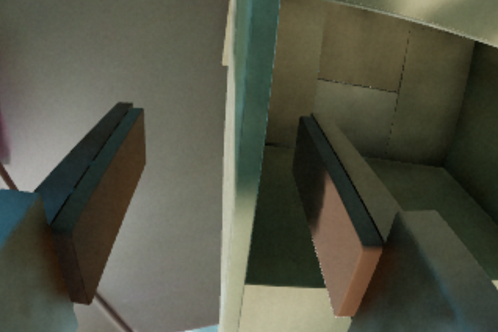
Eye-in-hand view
Measured sideways from the fingers, the position of the point at (476, 201) is 0.142 m right.
With respect to the fingers, the point at (334, 96) is located on the right.
Along the tool axis, the point at (476, 201) sits beyond the tool tip by 0.059 m.
In the gripper's frame, the point at (476, 201) sits relative to its pointing line, up or down, at 0.063 m down.
Looking down the gripper's axis, the fingertips are behind the point at (334, 96) by 0.104 m.
